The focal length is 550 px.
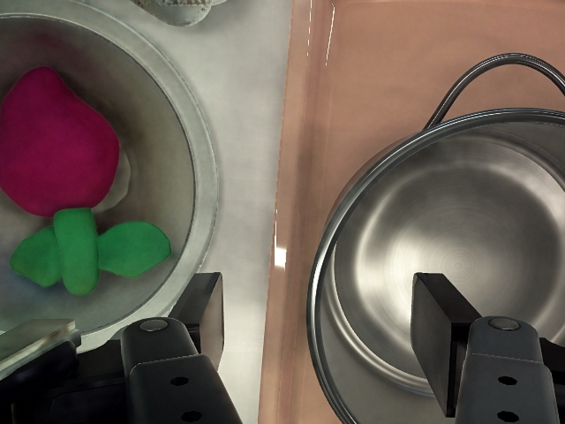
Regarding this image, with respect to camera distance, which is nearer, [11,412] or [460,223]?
[11,412]

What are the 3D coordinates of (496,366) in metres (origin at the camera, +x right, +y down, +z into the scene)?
(0.030, 0.022, 0.077)

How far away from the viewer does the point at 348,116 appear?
0.697 ft

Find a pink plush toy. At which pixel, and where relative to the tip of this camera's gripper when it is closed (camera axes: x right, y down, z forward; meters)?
[47,120], offset (-0.120, -0.069, 0.111)

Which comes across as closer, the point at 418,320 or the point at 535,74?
the point at 418,320

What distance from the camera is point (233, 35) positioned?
0.773 feet

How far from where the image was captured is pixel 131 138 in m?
0.30

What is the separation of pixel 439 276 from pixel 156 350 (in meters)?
0.08

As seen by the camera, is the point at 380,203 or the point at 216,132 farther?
the point at 216,132

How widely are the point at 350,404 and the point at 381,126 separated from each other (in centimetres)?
10.2

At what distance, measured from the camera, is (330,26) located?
206mm

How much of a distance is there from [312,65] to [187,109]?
0.215 ft

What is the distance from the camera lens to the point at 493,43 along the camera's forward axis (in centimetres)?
20.6

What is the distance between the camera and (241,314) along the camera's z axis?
10.12 inches

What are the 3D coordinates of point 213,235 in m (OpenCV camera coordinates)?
(-0.031, 0.011, 0.251)

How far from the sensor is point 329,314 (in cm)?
22.2

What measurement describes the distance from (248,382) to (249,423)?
0.02m

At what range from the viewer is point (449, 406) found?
0.369 feet
